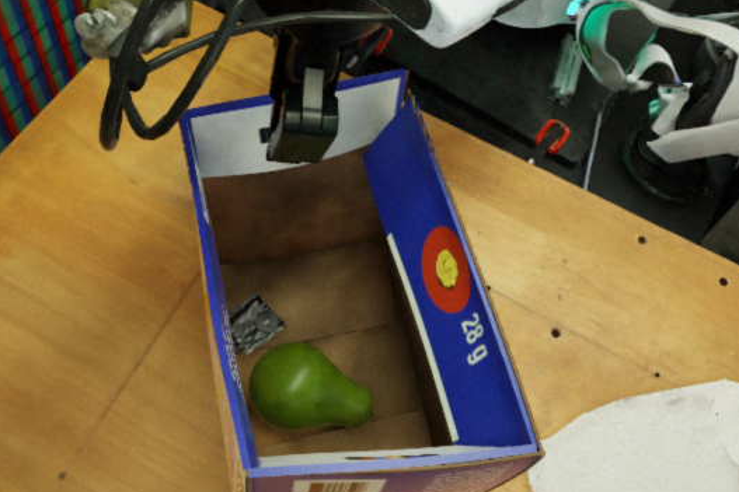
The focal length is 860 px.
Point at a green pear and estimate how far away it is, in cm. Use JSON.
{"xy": [303, 387], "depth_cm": 63.0}
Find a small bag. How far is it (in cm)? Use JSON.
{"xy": [244, 310], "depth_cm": 71.9}
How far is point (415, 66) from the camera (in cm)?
99.0
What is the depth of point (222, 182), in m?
0.639
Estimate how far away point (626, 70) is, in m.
0.980
